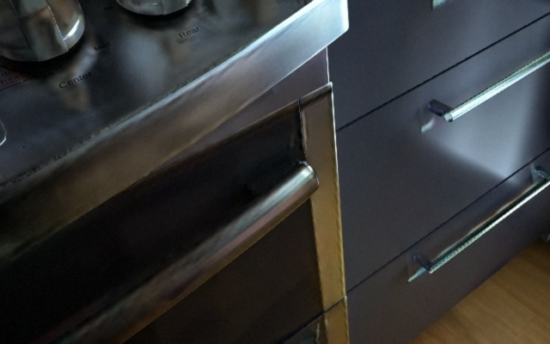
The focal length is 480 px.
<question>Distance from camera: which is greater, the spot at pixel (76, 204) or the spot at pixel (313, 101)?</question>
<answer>The spot at pixel (313, 101)</answer>
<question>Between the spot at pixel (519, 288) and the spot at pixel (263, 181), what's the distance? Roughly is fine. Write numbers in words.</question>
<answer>Ninety-eight centimetres</answer>
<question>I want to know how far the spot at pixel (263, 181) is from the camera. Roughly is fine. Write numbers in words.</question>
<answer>Thirty-nine centimetres</answer>
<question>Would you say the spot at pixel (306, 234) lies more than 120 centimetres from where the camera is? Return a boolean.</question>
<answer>False</answer>
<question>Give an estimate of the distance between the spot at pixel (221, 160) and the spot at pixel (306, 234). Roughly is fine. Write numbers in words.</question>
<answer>Fifteen centimetres</answer>
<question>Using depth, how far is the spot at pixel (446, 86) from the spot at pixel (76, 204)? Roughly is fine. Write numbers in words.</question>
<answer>Fifty centimetres</answer>
